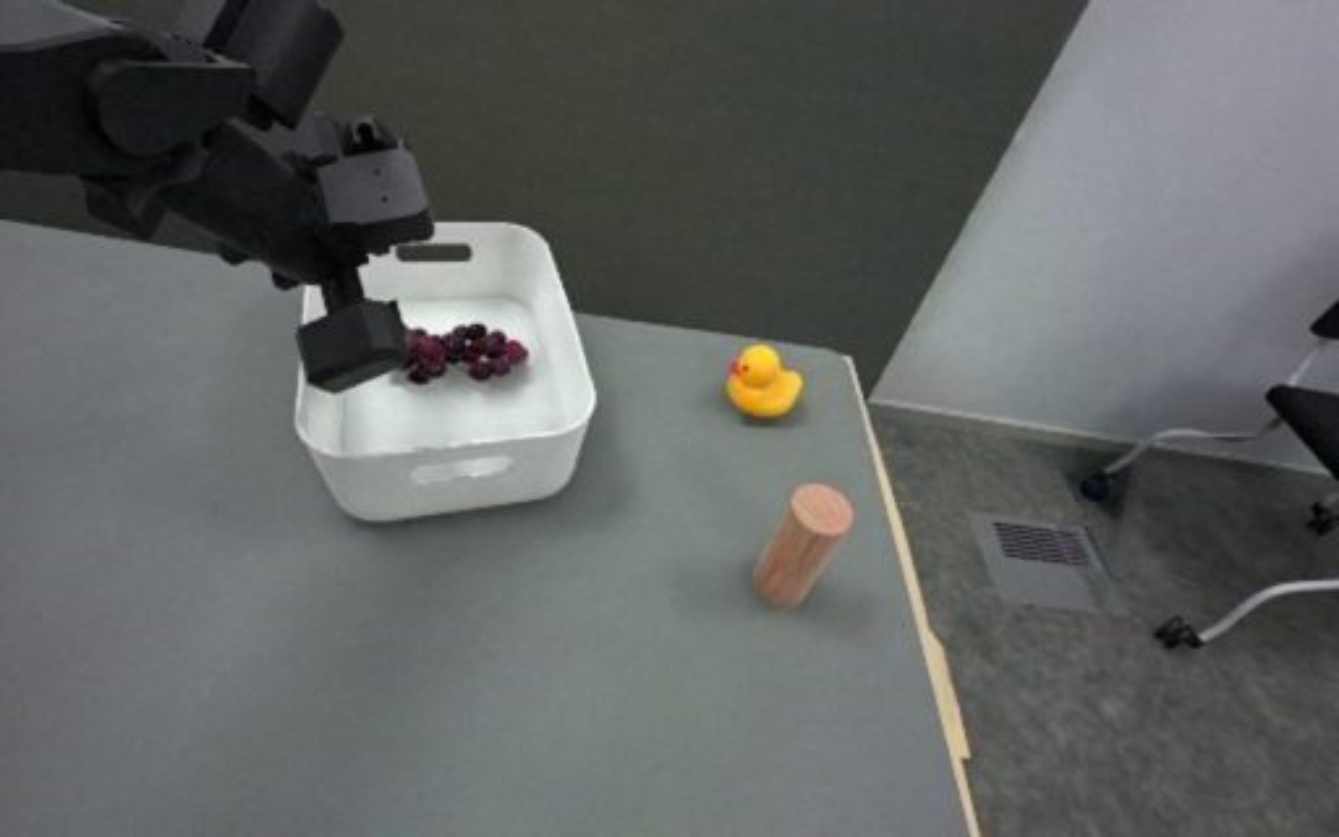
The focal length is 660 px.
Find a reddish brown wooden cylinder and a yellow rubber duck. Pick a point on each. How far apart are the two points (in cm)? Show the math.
Reddish brown wooden cylinder: at (809, 508), depth ≈ 46.1 cm
Yellow rubber duck: at (775, 388), depth ≈ 65.3 cm
Difference in the image plane ≈ 9.3 cm
Depth difference = 65.3 − 46.1 = 19.2 cm
Distance = √(difference in the image plane² + depth difference²) = √(9.3² + 19.2²) = 21.3 cm
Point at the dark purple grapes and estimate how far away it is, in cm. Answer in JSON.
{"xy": [448, 351], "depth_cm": 59.5}
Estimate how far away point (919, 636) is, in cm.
52.8
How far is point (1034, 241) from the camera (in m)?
1.508
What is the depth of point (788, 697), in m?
0.474
